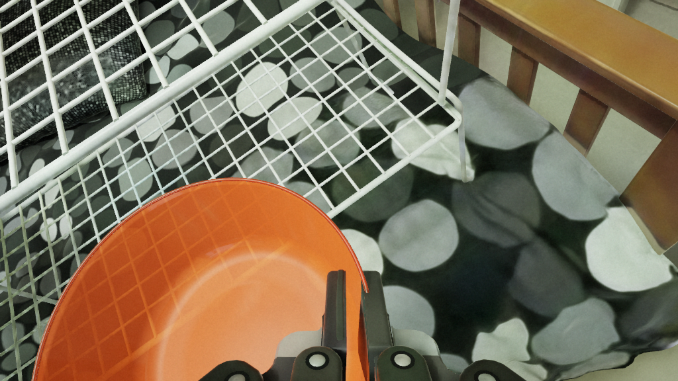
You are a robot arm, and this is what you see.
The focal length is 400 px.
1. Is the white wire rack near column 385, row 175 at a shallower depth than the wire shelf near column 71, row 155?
no
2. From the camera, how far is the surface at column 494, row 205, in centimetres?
The surface at column 494, row 205 sits 48.0 cm from the camera.
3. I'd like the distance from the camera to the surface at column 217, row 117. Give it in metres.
The surface at column 217, row 117 has a depth from the camera of 0.672 m.
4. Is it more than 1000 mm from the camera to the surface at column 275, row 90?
no
